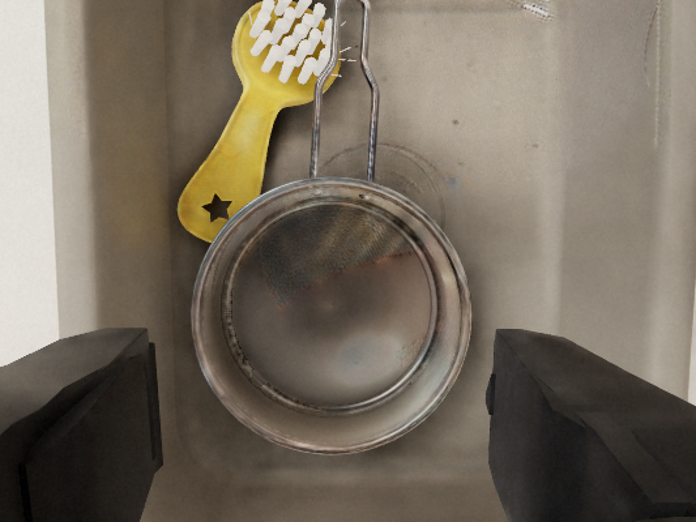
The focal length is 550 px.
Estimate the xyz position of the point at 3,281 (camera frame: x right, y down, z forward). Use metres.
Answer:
(-0.099, 0.006, 0.159)

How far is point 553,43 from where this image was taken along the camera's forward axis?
0.221m

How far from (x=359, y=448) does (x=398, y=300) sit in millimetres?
59

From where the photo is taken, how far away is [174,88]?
8.52 inches

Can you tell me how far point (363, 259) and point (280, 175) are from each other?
47 millimetres

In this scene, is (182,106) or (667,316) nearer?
(667,316)

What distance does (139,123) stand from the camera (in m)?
0.185

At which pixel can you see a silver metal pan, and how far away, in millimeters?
[375,326], 225 millimeters

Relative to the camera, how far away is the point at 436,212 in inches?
8.87

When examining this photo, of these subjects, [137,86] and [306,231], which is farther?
[306,231]

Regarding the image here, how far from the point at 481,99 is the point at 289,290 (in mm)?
109

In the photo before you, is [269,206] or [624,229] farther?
[269,206]

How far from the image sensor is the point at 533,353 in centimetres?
7.7

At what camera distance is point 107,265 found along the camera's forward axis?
16.1 centimetres

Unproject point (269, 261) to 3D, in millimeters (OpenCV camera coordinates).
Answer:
(-31, 0, 222)

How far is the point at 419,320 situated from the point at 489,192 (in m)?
0.059

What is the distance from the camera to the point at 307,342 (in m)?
0.224

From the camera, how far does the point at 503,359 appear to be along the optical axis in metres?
0.083
